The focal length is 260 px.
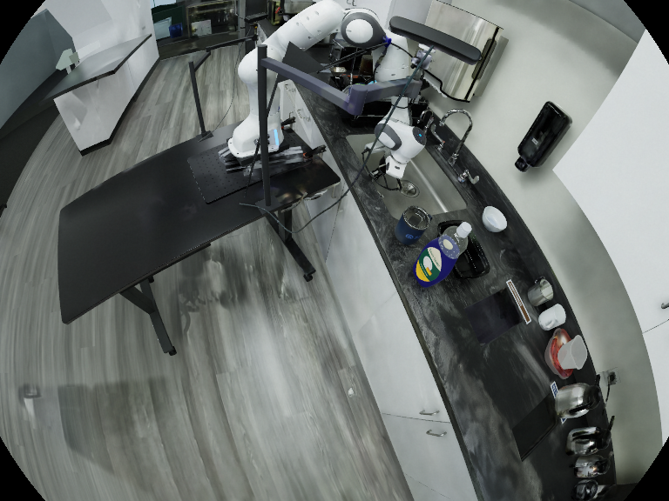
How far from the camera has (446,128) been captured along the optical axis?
1.15 m

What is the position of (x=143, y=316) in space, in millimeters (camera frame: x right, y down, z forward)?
(-1240, 427, 1363)

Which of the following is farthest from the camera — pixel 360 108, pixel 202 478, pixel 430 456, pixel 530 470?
pixel 202 478

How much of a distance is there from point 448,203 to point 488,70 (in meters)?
0.64

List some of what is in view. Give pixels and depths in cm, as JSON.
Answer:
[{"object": "blue dish soap bottle", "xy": [432, 267], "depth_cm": 69.7}, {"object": "cabinet door", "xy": [429, 450], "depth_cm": 75.0}]

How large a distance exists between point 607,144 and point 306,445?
5.607 ft

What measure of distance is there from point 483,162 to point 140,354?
2156 millimetres

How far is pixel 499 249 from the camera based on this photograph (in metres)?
0.92

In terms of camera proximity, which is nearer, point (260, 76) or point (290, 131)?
point (260, 76)

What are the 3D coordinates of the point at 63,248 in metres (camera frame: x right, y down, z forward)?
(-1.102, -0.009, 0.665)

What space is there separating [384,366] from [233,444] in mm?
958

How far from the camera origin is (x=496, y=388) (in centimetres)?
63.0

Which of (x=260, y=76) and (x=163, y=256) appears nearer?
(x=260, y=76)

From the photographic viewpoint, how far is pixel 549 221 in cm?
76.3

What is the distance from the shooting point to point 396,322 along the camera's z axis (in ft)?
2.81

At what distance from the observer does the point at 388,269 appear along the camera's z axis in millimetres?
826

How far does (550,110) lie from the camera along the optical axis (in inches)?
21.69

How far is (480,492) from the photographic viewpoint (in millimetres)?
454
